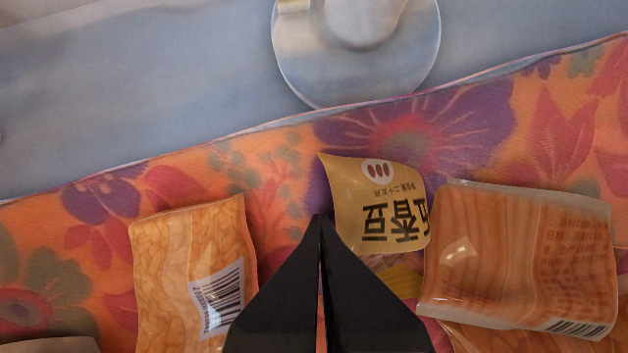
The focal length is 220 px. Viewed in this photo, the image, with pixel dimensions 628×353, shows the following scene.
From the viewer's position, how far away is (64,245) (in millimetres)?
130

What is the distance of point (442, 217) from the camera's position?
0.123 meters

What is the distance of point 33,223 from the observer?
12.5 cm

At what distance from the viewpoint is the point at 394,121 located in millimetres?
117

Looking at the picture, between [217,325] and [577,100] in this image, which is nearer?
[217,325]

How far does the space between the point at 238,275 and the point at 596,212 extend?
0.636 ft

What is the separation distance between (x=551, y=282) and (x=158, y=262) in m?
0.198

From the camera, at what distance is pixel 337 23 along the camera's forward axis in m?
0.110

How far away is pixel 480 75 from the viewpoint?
10.9 centimetres

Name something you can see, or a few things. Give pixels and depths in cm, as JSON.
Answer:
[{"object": "brown snack pack", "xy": [549, 259], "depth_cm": 11.5}]

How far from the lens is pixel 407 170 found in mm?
127

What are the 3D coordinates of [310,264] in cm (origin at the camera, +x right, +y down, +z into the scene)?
(-0.1, 2.9, 7.2)

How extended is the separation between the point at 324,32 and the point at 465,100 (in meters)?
0.085

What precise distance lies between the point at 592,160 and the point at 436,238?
0.113 meters

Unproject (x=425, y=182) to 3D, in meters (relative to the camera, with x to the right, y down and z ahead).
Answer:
(0.067, 0.004, 0.130)

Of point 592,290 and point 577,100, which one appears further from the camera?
point 577,100

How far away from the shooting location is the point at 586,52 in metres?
0.122
